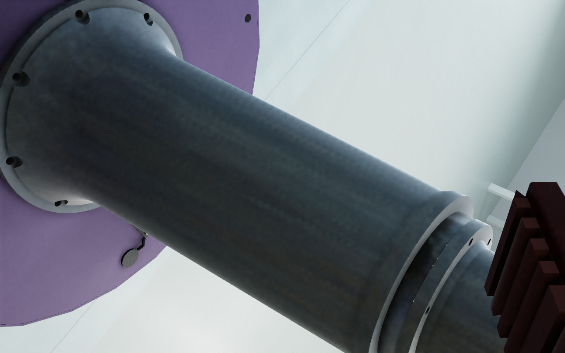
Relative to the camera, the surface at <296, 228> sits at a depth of 47.3 cm.
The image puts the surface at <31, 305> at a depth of 74.9 cm.
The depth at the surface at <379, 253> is 44.3 cm.
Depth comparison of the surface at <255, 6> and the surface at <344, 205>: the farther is the surface at <255, 6>.
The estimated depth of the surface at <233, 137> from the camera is 52.4 cm.
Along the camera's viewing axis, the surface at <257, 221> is 48.9 cm out.
